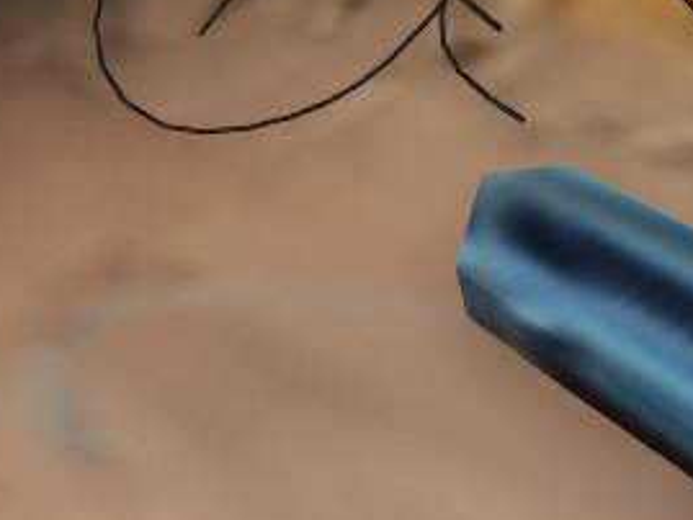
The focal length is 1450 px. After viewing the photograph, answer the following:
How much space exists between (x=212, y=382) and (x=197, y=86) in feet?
0.285

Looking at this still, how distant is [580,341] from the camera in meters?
0.196

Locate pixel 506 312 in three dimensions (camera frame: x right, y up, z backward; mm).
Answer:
(23, -8, -209)

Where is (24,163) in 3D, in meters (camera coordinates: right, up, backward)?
(-0.060, 0.018, -0.293)

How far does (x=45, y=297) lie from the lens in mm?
257

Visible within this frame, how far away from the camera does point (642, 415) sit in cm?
18.9

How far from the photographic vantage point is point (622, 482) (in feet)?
0.633

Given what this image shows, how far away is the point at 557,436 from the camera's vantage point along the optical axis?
0.665 feet

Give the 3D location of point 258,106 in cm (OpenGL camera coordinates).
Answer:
(-1.6, 2.9, -28.5)

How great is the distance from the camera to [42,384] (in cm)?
23.9

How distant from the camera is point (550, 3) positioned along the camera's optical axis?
28.7cm

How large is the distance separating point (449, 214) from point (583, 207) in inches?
1.32

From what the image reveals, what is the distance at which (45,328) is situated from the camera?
25.0 centimetres

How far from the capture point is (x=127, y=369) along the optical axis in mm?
236

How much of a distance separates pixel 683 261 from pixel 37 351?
0.352 feet
